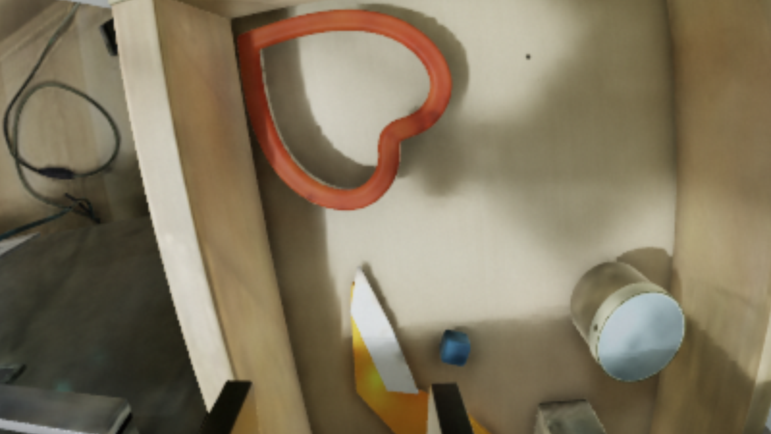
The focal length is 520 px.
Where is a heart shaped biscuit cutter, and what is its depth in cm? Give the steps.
Position in the image: (349, 201)
Edges: (252, 127), (452, 87)
Size in pixels = √((452 − 252)² + (127 − 87)²) = 204 px
Real size ≈ 9.7 cm
Depth = focal length × real size ÷ size in pixels = 520 × 9.7 ÷ 204 = 24.7 cm
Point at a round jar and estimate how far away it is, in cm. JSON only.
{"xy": [627, 338], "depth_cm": 25.8}
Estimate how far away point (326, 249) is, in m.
0.304
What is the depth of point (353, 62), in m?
0.266
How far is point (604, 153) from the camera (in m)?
0.279
